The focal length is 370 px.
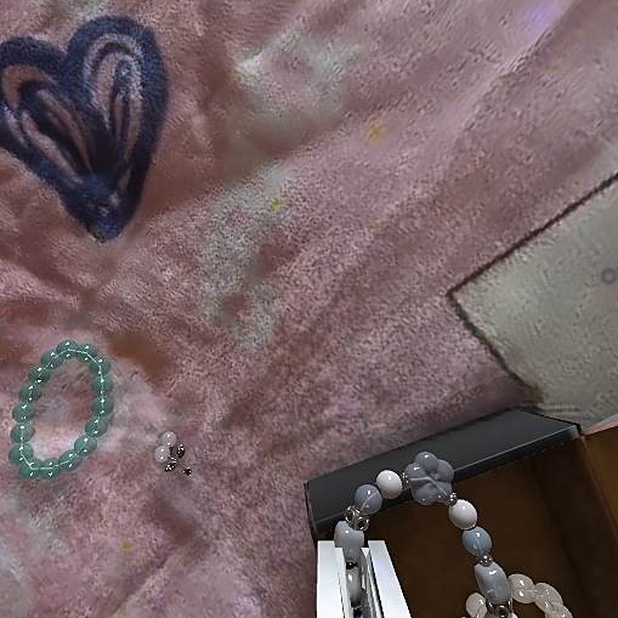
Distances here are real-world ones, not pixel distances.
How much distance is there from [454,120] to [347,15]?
79mm

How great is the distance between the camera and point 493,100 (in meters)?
0.177

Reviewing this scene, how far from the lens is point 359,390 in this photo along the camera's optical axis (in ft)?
0.568

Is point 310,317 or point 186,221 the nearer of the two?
point 310,317

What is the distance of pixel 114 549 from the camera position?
18.7cm

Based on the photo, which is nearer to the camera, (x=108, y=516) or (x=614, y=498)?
(x=614, y=498)

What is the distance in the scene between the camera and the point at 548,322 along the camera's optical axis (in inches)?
6.75

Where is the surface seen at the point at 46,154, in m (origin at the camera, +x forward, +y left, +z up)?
(0.214, 0.155, 0.091)

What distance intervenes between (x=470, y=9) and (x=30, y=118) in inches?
9.62

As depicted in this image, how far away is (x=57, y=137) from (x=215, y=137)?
9.7 centimetres

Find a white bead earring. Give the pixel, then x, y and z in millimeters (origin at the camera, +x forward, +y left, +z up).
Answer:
[163,454], at (189, 76, -76)

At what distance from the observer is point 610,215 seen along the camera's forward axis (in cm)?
17.5

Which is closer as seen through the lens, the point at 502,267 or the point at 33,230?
the point at 502,267

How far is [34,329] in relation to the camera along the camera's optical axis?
0.211 meters

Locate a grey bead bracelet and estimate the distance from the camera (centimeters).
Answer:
(350,537), 10.0 centimeters

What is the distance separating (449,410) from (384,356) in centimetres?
4.1

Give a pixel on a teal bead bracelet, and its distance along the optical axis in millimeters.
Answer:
(98,389), 196 millimeters

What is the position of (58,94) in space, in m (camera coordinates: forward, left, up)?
(0.209, 0.144, 0.123)

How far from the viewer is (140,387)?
0.204m

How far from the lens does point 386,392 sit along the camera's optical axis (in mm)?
171
